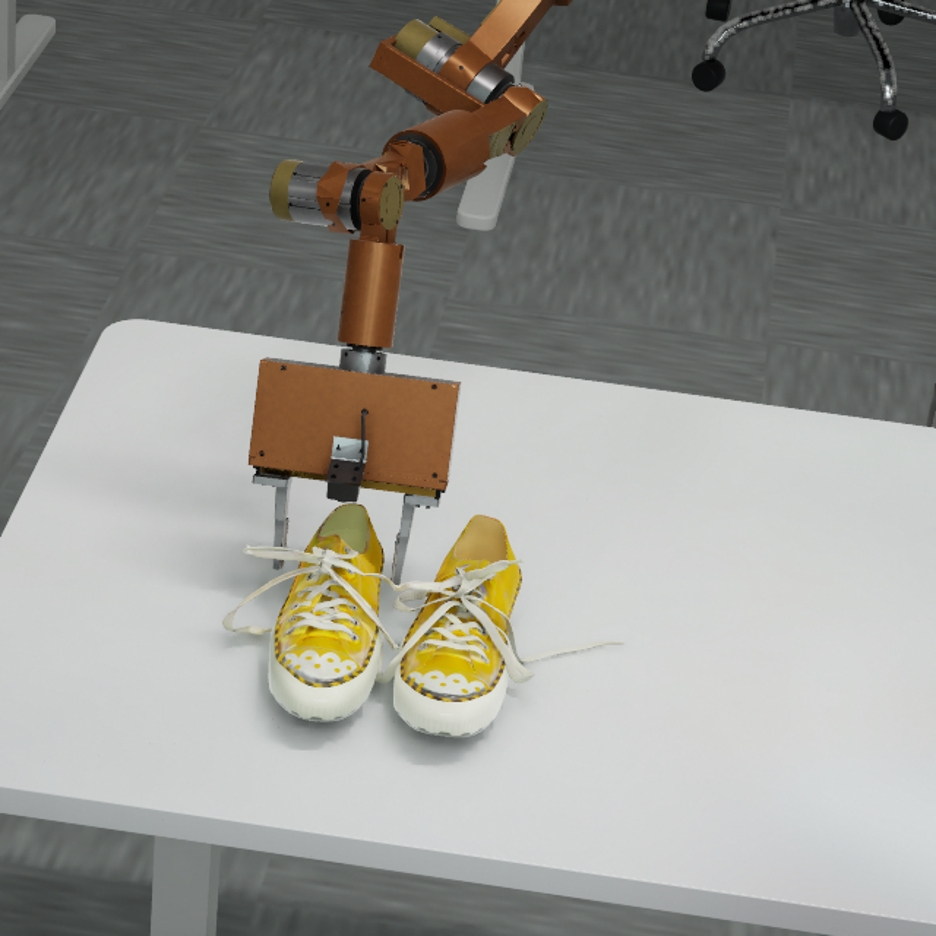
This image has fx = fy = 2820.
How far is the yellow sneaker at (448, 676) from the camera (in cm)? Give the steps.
Physical span ≈ 8.6 cm
Edge pixels: (414, 643), (492, 720)
Span in pixels = √((492 - 414)² + (720 - 643)²) = 110 px
Distance from the camera = focal length × physical span / span in pixels = 2820 × 8.6 / 110 = 220.5 cm
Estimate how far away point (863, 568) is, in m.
2.360
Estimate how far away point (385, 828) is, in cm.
200.1
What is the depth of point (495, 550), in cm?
226.2
